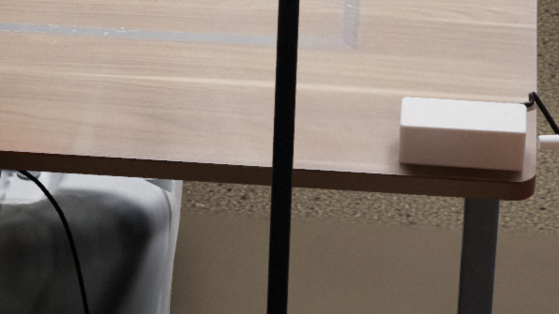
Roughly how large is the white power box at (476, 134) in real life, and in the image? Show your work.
True size ≈ 13.6 cm
Edge pixels: (399, 130), (526, 138)
Apparent size = sqrt((526 - 399)^2 + (138 - 130)^2) = 127 px
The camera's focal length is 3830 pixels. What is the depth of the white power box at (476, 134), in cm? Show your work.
Distance from the camera = focal length * true size / apparent size = 3830 * 13.6 / 127 = 410.1 cm
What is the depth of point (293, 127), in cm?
400.1
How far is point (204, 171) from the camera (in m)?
4.158
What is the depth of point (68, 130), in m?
4.209
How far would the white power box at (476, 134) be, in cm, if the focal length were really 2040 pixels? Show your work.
Distance from the camera = focal length * true size / apparent size = 2040 * 13.6 / 127 = 218.5 cm
